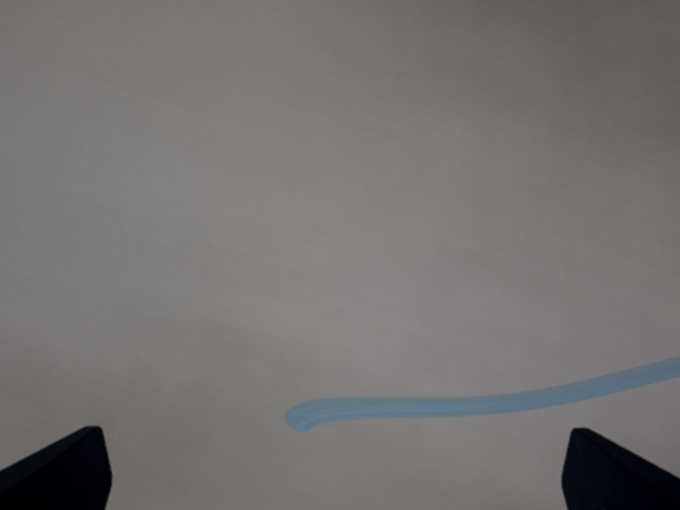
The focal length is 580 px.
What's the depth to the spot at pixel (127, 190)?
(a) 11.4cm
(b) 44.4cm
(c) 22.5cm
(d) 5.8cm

c

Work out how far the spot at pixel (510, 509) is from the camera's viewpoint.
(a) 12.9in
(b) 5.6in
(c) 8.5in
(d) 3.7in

c

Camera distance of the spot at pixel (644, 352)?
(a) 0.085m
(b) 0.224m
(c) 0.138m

b

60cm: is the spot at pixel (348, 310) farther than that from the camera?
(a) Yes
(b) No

b

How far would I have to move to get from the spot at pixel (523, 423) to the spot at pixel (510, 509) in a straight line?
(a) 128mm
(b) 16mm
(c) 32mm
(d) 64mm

c

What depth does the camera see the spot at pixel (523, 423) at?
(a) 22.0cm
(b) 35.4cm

a

